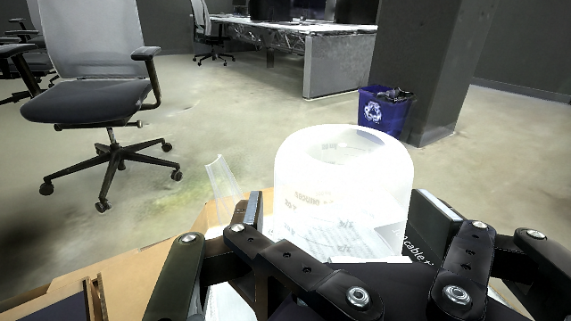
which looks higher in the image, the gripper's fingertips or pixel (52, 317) the gripper's fingertips
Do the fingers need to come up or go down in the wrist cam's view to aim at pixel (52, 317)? down
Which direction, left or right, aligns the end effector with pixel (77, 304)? left
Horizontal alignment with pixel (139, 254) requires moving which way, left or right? left
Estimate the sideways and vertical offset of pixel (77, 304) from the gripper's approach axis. left 213 mm, down 123 mm
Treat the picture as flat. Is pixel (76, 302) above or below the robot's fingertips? below
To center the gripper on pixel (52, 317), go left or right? left
